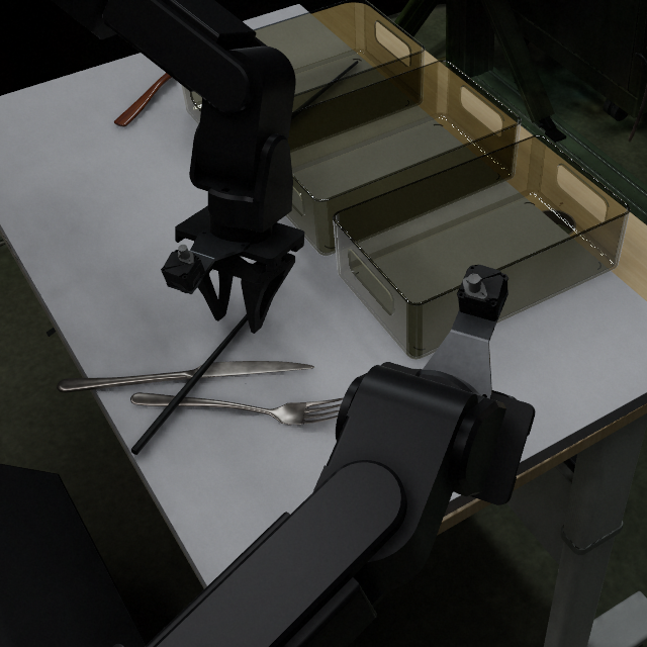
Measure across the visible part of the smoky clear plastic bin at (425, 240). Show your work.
Physical size ≈ 27.5 cm
Opposite edges: (355, 295), (601, 182)
Apparent size = √((601 - 355)² + (295 - 182)²) = 271 px
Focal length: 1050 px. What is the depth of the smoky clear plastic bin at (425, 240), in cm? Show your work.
Depth = focal length × physical size / apparent size = 1050 × 27.5 / 271 = 106.5 cm
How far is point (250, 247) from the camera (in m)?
0.928
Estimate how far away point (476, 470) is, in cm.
58.5
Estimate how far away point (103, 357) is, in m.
0.990
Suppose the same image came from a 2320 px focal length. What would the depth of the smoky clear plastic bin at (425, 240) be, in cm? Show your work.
Depth = focal length × physical size / apparent size = 2320 × 27.5 / 271 = 235.4 cm
